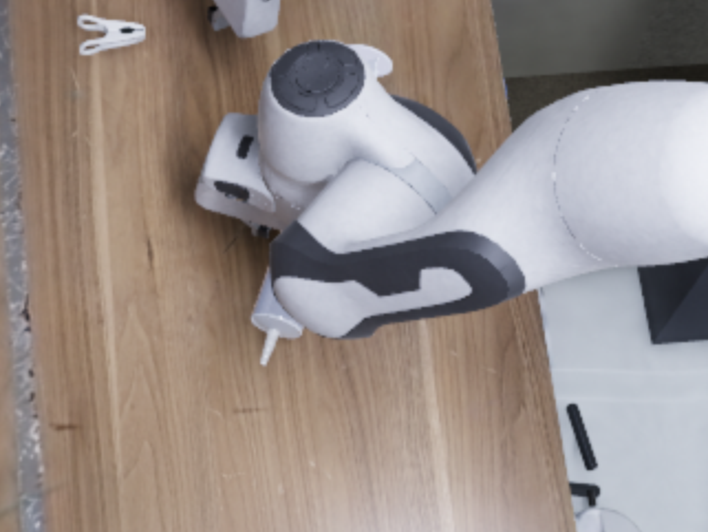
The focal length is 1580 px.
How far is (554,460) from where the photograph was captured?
1381 mm

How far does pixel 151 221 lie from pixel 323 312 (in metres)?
0.359

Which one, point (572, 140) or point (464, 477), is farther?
point (464, 477)

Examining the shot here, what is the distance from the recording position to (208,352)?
4.589 feet

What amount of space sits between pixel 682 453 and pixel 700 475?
0.033 metres

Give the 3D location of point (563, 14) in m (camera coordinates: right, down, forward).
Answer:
(0.307, -0.368, 2.350)

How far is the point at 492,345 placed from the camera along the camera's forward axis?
1.419m

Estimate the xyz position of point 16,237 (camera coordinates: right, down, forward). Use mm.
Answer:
(-307, -26, 1429)

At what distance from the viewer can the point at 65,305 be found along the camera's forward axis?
1.407 metres

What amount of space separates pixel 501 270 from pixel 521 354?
43.7 centimetres

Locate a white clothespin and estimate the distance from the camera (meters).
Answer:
[135, 34], 1.504 meters

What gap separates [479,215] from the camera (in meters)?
0.991

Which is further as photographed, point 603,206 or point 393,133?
point 393,133

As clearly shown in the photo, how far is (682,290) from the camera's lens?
1.800 m

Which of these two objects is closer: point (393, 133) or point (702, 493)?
point (393, 133)

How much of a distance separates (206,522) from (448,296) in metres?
0.407

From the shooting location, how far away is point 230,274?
142.9 centimetres

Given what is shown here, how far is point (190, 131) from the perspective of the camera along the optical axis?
1482 millimetres
